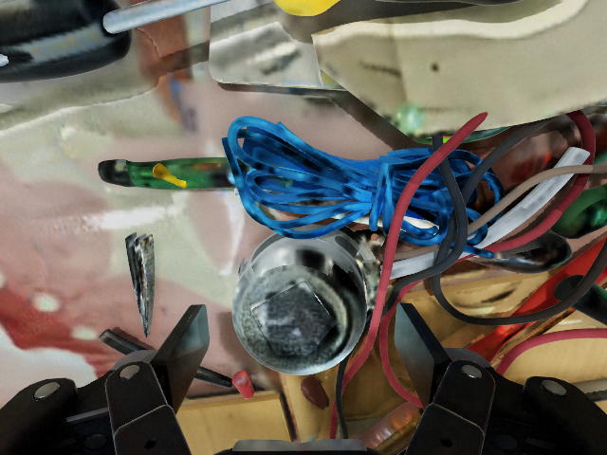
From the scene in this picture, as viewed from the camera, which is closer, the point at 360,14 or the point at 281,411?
the point at 360,14

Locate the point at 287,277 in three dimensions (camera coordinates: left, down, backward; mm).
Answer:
(7, 22, -123)

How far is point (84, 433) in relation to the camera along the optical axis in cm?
7.4

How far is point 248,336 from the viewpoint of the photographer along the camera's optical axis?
0.421 feet

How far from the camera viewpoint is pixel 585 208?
5.60 inches

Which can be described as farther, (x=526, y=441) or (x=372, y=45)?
(x=372, y=45)

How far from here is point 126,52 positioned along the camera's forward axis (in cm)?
11.9

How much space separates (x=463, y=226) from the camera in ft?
0.423

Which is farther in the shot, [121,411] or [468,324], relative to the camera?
[468,324]

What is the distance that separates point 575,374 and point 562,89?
197 mm

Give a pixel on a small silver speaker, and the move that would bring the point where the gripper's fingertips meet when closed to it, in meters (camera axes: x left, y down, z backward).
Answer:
(285, 331), offset (0.007, 0.007, 0.013)

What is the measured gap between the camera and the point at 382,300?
0.153 meters

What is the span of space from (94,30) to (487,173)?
0.567ft

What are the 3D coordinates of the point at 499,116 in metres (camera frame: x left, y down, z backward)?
(-0.083, -0.047, -0.120)

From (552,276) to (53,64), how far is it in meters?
0.268

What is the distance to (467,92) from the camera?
120mm

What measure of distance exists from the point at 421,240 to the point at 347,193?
0.046 metres

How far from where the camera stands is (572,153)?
0.134 metres
